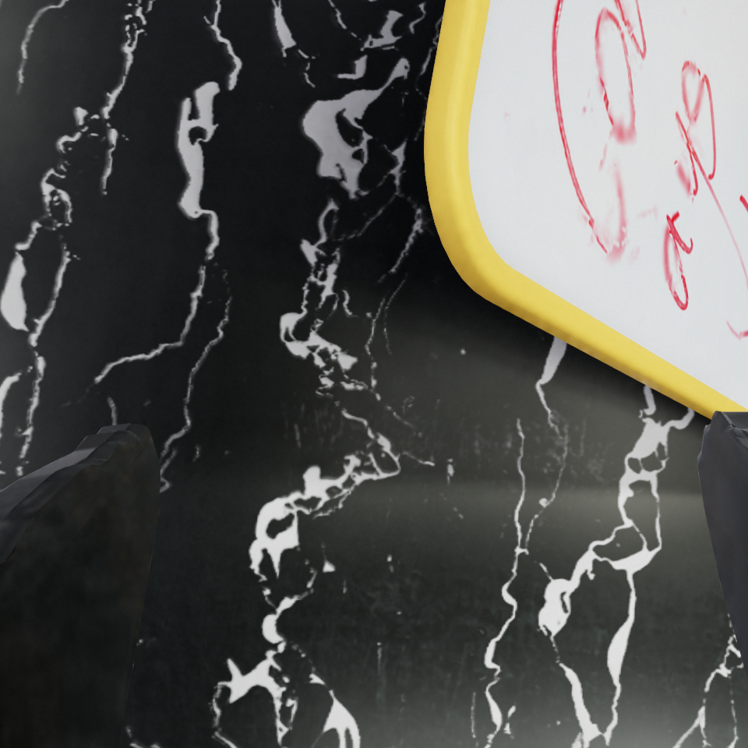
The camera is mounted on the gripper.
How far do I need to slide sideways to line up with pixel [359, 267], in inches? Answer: left 1.0in
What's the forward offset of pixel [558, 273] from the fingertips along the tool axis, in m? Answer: approx. 0.060m
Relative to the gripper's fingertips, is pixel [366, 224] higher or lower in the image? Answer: higher
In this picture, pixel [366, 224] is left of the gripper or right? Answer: left
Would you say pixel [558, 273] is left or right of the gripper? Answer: right
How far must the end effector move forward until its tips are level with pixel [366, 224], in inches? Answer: approx. 8.2in
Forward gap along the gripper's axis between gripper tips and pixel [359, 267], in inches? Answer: approx. 7.7in
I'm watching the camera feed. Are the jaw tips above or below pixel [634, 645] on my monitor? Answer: above
